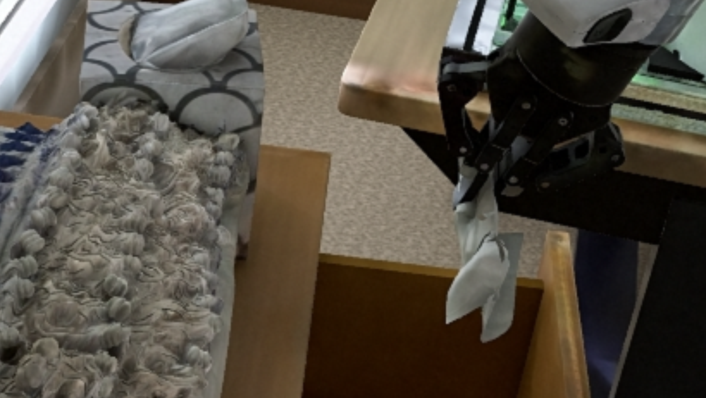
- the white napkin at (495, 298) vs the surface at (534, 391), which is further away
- the surface at (534, 391)
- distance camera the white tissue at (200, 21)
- 884 millimeters
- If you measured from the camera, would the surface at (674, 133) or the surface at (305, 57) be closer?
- the surface at (674, 133)
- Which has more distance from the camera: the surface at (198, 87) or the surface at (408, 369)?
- the surface at (408, 369)
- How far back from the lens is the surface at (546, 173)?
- 860 millimeters
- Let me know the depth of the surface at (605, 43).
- 760 millimeters
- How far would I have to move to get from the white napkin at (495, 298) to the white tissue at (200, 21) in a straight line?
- 255 millimeters
